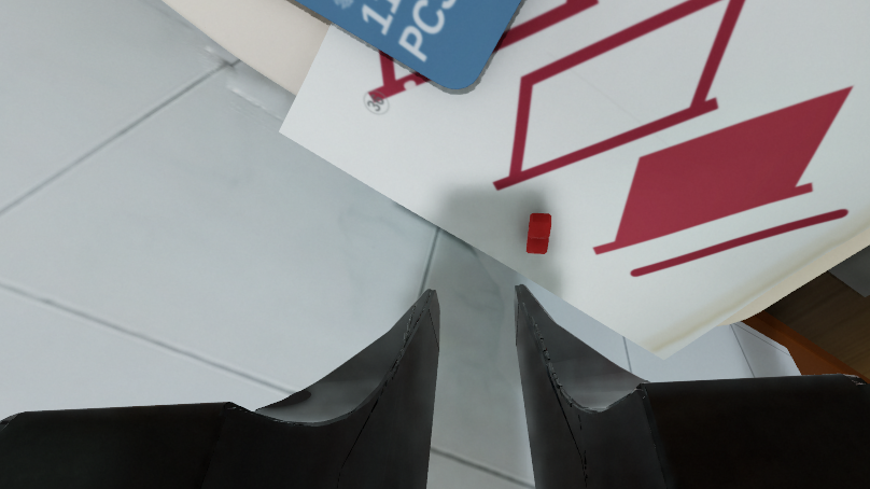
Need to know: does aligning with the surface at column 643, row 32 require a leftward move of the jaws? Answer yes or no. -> no
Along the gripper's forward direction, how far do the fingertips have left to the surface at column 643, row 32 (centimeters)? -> around 5.1 centimeters
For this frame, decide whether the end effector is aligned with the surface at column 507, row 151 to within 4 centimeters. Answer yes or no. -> yes
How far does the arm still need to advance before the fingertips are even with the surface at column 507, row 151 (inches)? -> around 1.9 inches
